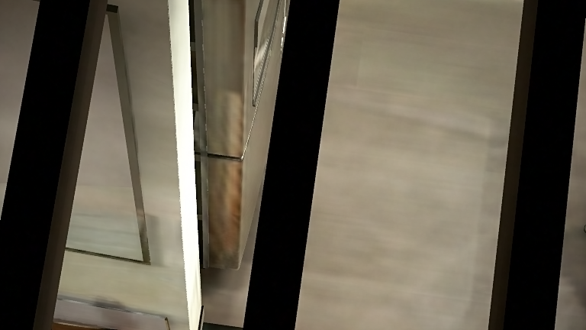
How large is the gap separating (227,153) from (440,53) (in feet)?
3.766

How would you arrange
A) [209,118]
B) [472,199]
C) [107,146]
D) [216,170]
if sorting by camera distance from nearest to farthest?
[107,146], [209,118], [216,170], [472,199]

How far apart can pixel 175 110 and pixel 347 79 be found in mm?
1933

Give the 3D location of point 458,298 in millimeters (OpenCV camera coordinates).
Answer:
(366, 295, 4771)

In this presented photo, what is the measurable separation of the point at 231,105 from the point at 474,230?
1.291m

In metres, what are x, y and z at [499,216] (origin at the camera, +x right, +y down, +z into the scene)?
(0.463, 0.116, 4.830)

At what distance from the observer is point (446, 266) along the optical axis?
4.792m

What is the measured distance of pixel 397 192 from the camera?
190.55 inches

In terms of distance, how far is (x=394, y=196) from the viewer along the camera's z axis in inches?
190.41

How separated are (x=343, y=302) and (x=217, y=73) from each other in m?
1.347

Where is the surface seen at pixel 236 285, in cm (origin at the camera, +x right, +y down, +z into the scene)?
(-12.4, 26.6, 476.4)

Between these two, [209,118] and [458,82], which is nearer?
[209,118]

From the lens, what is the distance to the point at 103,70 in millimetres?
2891

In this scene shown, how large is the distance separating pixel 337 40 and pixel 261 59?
1180 mm

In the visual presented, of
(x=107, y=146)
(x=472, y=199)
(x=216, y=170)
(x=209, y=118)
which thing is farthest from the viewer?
(x=472, y=199)

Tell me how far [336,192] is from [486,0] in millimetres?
584

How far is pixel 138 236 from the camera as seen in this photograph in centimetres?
367.1

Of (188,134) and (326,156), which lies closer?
(188,134)

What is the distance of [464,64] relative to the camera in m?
4.936

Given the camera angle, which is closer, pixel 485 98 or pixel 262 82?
pixel 262 82

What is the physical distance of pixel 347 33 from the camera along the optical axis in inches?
194.83

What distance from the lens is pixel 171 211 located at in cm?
348.9

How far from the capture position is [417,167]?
15.940 ft
